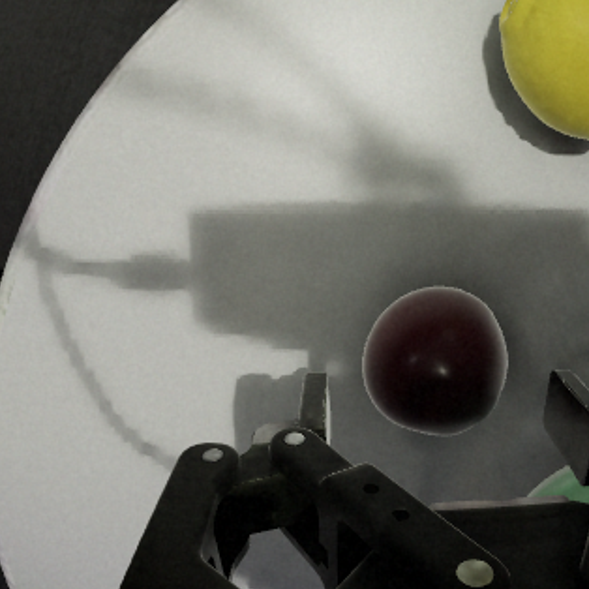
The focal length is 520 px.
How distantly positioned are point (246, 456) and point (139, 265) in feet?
0.352

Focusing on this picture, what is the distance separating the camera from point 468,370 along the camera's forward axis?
15.0cm

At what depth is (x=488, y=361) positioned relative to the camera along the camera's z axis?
15.4cm

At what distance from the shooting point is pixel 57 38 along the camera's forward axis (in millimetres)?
1162

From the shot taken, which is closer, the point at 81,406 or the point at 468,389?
the point at 468,389

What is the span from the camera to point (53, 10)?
3.745 feet

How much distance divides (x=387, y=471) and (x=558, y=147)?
154 mm

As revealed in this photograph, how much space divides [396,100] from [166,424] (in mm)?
160

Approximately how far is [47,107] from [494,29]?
4.350 ft

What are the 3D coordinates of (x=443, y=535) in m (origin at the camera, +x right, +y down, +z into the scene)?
(0.024, 0.038, 0.075)

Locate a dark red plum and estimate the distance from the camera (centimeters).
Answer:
(445, 357), 15.0 centimeters

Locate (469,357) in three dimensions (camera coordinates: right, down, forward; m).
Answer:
(0.053, 0.018, 0.151)

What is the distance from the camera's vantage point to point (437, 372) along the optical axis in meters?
0.150

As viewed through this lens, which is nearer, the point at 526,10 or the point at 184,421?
the point at 526,10

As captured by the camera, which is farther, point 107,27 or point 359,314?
point 107,27

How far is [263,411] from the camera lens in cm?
21.2

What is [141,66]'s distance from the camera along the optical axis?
180 millimetres

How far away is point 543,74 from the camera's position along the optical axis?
0.436 feet
